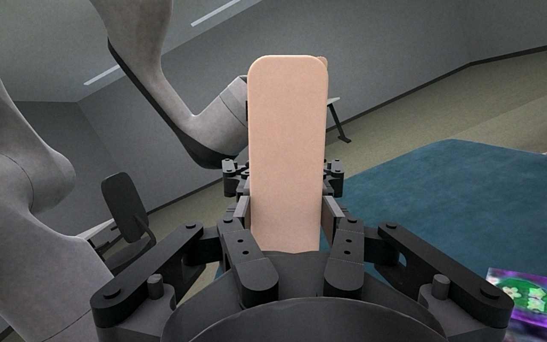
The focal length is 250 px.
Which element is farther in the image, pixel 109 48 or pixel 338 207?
pixel 109 48

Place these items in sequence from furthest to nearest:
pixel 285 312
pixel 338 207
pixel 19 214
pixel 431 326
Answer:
pixel 19 214 > pixel 338 207 > pixel 431 326 > pixel 285 312

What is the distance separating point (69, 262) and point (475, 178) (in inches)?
26.91

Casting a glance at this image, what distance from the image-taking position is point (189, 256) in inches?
4.85

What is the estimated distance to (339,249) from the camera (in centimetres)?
9.6

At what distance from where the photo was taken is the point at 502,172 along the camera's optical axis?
46.0 cm

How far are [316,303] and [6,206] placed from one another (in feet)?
1.239

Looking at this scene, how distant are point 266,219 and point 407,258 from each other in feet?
0.306

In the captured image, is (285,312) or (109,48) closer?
(285,312)

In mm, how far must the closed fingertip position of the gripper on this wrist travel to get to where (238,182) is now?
66

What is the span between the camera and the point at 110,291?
0.261 ft

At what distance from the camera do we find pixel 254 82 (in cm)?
15.2

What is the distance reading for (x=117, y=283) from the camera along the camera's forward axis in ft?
0.280

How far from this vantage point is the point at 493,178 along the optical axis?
455 millimetres

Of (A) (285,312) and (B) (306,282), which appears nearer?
(A) (285,312)

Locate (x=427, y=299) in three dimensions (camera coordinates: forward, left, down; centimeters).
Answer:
(8.8, -5.5, 4.6)

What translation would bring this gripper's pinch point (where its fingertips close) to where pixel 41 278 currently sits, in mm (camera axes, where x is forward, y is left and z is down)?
(120, 285, 100)

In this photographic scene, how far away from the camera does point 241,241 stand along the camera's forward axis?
4.10 inches

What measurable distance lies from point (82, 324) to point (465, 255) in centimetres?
51.2

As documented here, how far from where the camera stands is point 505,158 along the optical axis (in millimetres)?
494

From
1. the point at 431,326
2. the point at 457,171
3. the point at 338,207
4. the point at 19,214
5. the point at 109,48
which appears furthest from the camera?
the point at 457,171

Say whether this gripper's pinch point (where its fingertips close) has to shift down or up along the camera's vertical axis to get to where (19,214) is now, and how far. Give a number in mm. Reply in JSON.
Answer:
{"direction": "down", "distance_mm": 21}

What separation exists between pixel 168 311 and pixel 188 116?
36.8 cm

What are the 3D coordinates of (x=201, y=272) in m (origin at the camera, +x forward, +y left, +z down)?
(0.126, 0.037, 0.052)

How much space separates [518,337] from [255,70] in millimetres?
319

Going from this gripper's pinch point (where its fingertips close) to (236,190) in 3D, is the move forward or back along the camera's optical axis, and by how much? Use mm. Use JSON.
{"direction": "forward", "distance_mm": 20}

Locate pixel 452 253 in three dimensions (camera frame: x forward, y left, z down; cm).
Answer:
(34.8, -25.3, 11.6)
